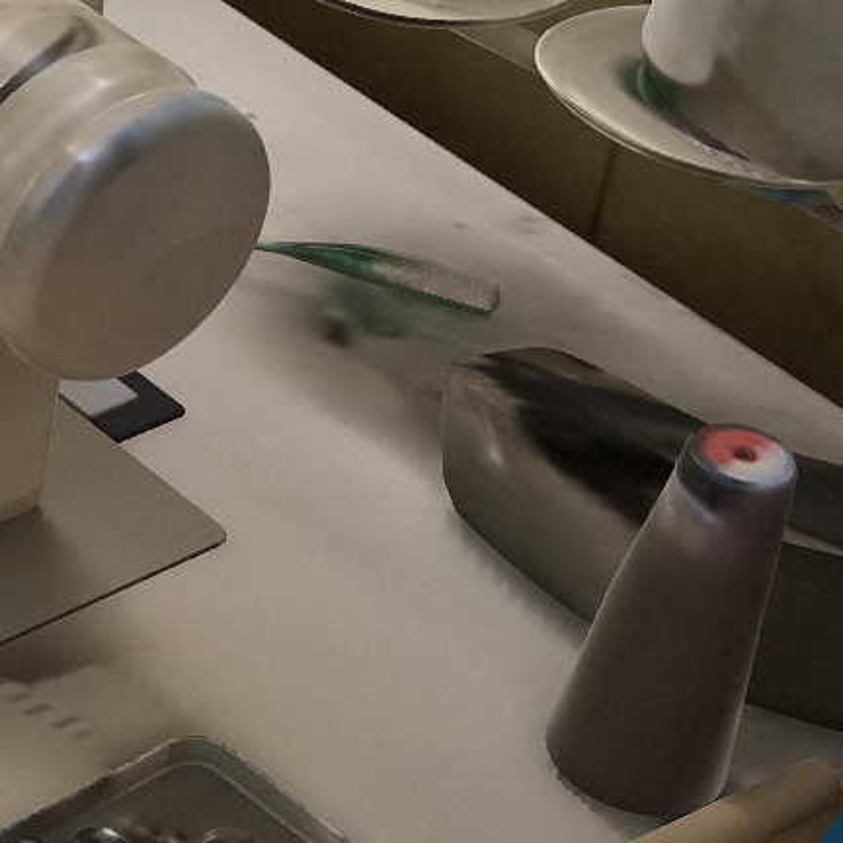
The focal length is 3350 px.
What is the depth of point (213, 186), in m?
0.93
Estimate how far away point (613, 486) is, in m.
1.03
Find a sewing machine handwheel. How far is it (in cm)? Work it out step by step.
Position in the image: (79, 174)
Opposite edges: (6, 343), (196, 85)
Size in pixels = sqrt((196 - 6)^2 + (343 - 85)^2) = 320 px
Actual size: about 8.7 cm
Distance = focal length * actual size / size in pixels = 3350 * 8.7 / 320 = 91.1 cm
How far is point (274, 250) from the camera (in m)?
1.20
